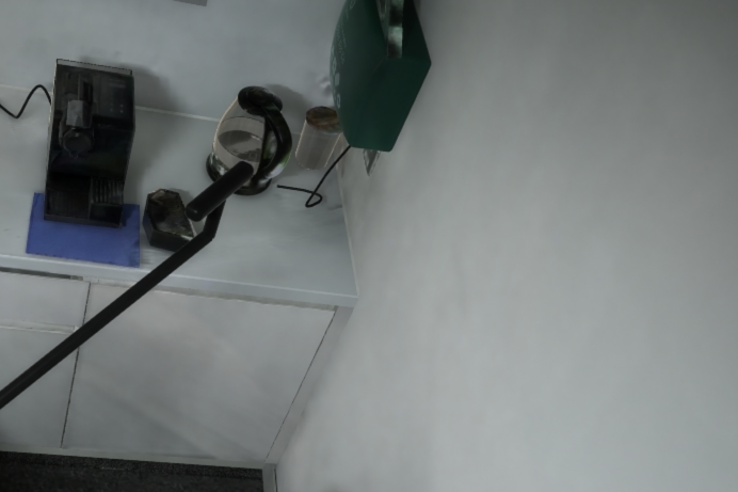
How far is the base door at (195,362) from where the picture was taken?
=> Approx. 8.4 ft
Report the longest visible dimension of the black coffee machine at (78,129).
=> Approx. 1.2 ft
